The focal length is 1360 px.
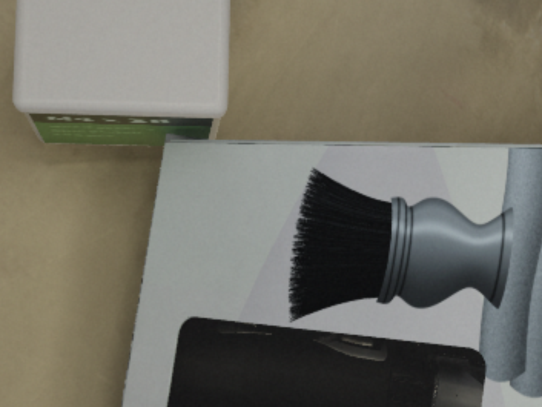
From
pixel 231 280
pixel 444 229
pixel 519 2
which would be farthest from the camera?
pixel 519 2

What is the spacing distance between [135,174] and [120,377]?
95 mm

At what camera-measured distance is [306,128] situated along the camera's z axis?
65.8 cm

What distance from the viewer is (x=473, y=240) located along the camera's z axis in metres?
0.489

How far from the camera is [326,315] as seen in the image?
520 millimetres

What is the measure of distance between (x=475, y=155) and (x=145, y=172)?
0.666 ft

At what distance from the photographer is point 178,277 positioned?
569 millimetres

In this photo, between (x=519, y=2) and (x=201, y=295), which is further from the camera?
(x=519, y=2)

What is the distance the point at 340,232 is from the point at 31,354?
184 mm

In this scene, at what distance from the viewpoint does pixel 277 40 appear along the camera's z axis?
2.170 ft

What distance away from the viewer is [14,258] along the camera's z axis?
0.637 meters

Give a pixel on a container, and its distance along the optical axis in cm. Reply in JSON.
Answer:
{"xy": [85, 65], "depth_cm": 54.5}

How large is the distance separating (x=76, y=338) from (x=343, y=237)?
17.0 cm

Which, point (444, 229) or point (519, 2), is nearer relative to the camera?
point (444, 229)

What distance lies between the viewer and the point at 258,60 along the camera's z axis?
0.659 m

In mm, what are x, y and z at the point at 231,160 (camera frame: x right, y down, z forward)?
(-16, -18, 564)

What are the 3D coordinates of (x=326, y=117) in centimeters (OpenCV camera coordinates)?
(2.7, -4.1, 65.9)

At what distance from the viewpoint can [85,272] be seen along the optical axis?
2.098ft
